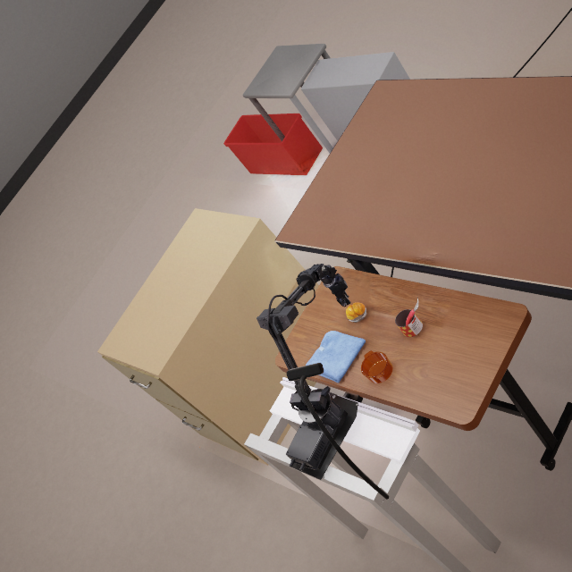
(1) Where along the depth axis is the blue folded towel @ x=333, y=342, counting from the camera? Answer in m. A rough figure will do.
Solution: 2.6
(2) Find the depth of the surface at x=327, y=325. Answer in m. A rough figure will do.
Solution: 2.7
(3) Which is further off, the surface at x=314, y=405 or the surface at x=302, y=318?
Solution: surface at x=302, y=318
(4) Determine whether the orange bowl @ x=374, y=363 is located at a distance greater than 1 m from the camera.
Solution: Yes.
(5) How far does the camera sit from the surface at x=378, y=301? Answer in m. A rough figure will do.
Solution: 2.7
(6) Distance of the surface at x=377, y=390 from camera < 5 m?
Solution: Yes.
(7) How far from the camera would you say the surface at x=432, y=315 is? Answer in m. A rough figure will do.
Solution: 2.5
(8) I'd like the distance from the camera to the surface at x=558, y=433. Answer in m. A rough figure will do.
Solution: 2.8
